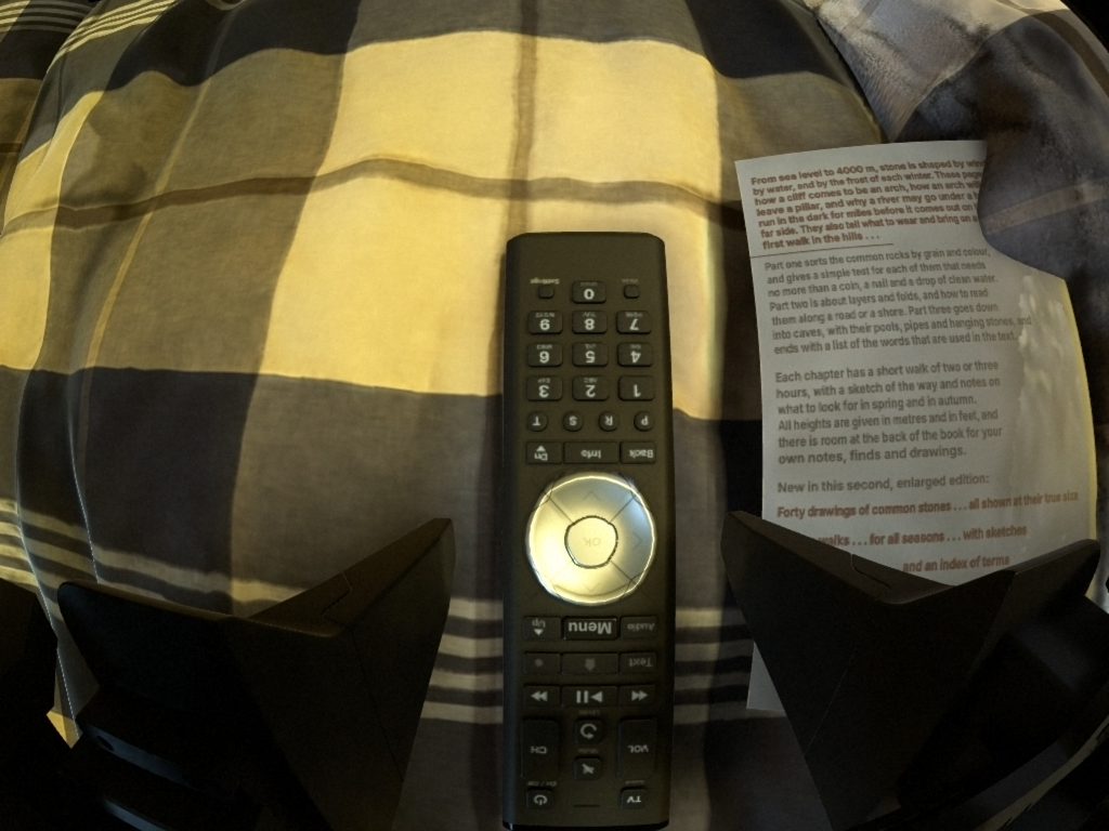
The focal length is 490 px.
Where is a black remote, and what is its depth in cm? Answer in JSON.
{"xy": [569, 397], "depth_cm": 13.3}
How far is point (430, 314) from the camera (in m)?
0.147
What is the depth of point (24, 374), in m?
0.127
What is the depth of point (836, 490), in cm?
11.3
